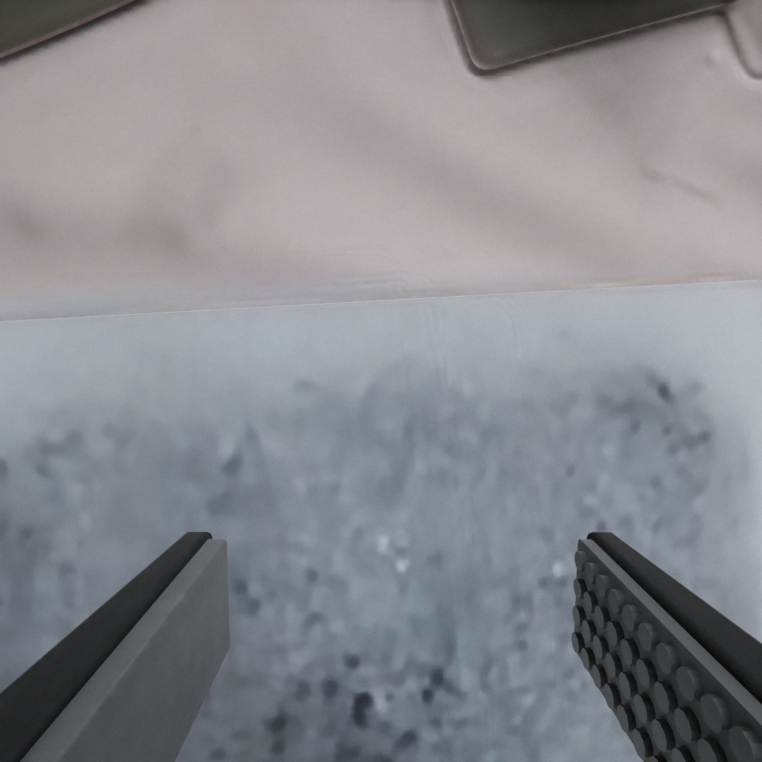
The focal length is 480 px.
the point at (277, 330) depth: 15.9 cm
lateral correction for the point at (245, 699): left
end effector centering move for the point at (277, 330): left 3.7 cm and up 4.6 cm
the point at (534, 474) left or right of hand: right
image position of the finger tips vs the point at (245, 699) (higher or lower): higher
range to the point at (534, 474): 16.0 cm
